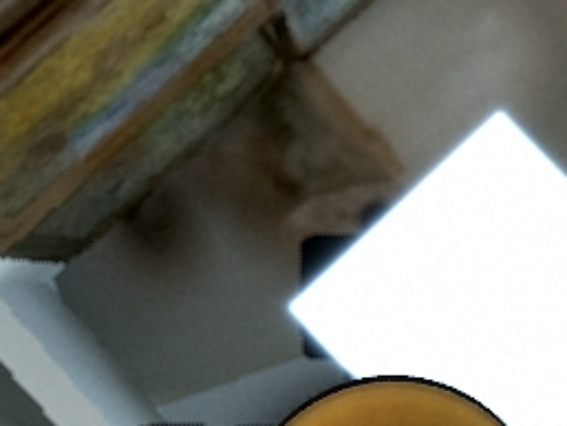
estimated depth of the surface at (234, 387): 14.8 centimetres.
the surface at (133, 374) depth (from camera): 15.0 centimetres.
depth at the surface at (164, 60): 15.4 centimetres.
